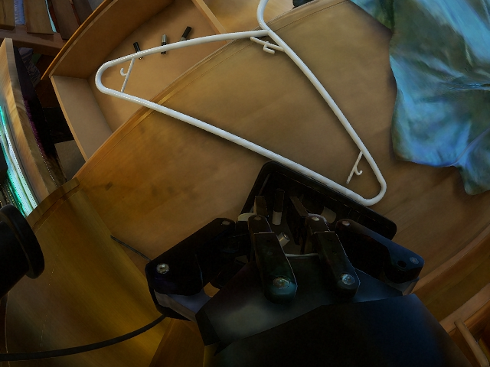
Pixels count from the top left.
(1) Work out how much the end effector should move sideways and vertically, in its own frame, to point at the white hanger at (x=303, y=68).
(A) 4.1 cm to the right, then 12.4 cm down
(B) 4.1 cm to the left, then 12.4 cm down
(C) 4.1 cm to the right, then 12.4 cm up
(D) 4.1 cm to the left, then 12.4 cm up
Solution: (C)
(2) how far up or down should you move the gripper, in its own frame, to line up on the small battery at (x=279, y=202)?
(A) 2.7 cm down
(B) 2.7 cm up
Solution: (A)
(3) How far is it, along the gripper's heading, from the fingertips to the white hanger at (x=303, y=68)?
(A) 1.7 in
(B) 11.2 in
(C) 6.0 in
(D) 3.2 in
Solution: (D)
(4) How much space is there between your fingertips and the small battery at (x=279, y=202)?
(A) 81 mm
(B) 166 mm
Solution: (A)
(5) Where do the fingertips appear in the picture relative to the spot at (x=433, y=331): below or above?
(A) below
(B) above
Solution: (B)
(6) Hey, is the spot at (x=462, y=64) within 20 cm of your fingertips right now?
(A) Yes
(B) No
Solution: (B)
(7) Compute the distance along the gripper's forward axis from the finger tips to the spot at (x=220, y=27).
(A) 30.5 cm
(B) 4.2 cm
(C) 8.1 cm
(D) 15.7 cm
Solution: (D)
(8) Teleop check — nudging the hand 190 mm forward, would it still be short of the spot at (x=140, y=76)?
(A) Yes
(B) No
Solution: (A)
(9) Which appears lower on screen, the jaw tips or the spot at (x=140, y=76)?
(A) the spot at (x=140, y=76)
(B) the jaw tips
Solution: (B)
